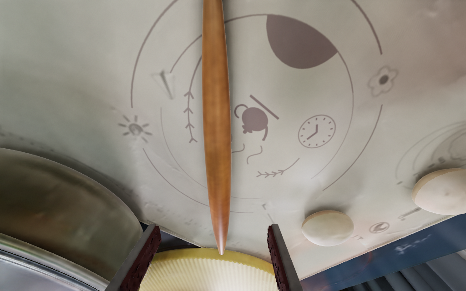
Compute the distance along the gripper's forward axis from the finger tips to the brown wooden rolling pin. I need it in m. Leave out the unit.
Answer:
0.040
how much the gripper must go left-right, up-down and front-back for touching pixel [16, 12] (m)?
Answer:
0.155 left, 0.167 up and 0.053 forward
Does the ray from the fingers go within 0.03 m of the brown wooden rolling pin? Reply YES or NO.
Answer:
NO
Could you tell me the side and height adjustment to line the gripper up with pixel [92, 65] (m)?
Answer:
0.111 left and 0.131 up
